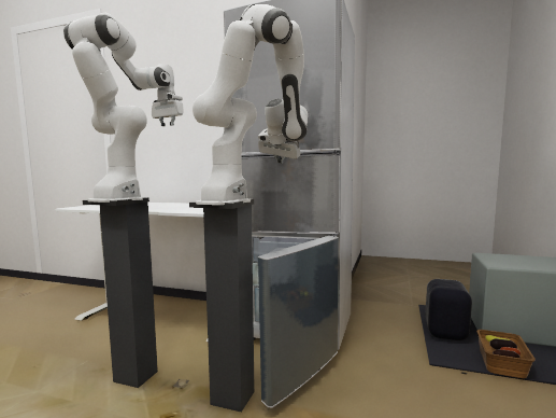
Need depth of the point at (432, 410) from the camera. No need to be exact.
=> 1.4 metres
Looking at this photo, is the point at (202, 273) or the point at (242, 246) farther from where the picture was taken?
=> the point at (202, 273)
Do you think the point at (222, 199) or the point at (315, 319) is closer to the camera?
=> the point at (222, 199)
